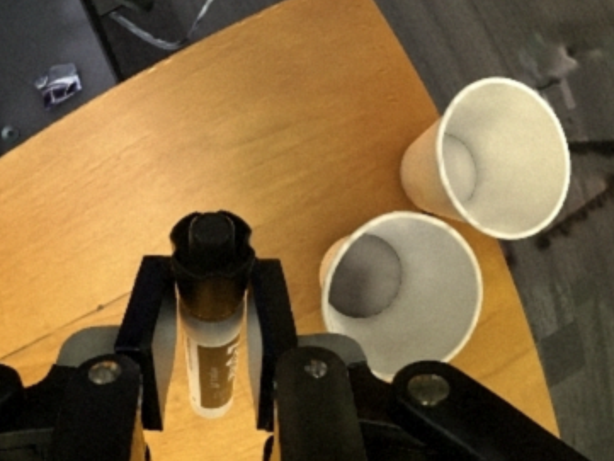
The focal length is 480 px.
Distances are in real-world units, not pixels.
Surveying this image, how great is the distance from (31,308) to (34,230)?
62 millimetres

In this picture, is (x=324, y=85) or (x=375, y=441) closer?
(x=375, y=441)

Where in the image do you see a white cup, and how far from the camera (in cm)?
(519, 160), 30.2 cm

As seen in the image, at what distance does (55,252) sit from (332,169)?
0.711 feet

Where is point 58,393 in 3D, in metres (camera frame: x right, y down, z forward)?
(-0.040, 0.027, 0.069)

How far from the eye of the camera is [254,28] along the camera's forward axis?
1.124 feet

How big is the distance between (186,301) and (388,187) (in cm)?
27.0

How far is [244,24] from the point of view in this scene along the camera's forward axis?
341 mm

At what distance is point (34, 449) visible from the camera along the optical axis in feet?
0.20

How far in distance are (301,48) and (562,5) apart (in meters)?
1.41

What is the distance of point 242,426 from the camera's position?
0.35 meters

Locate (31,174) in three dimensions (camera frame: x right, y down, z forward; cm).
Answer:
(-20.8, -4.5, 32.3)

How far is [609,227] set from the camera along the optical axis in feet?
4.41

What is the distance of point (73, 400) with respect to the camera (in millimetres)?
64

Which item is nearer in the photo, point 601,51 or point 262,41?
point 262,41

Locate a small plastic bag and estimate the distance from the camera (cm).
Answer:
(58, 77), 42.4 cm

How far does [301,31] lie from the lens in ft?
1.14

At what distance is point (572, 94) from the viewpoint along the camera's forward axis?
1318mm
